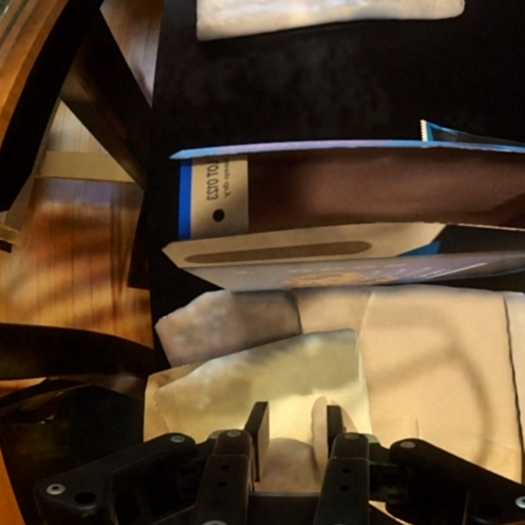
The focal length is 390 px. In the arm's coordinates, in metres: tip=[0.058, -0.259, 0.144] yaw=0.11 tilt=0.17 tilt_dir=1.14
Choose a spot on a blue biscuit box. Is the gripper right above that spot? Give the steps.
Blue biscuit box: at (376, 204)
Going straight down, the gripper lands at: (293, 403)
Offset right in the image: about 0.047 m
Offset up in the image: about 0.116 m
Image right, in the arm's axes = (cos(yaw), sin(yaw)) = (cos(0.11), sin(0.11)) = (0.994, 0.110)
Image up, in the arm's axes = (-sin(yaw), cos(yaw)) = (-0.110, 0.994)
Move = offset right * image right + offset up * image up = 0.047 * (0.994, 0.110) + 0.116 * (-0.110, 0.994) = (0.034, 0.120) m
Target = tip + move = (0.058, -0.259) + (0.034, 0.120) = (0.092, -0.139) m
Length of the move = sqrt(0.034^2 + 0.120^2) = 0.125 m
Lined up (within 0.02 m)? 0.125 >= 0.02, so no
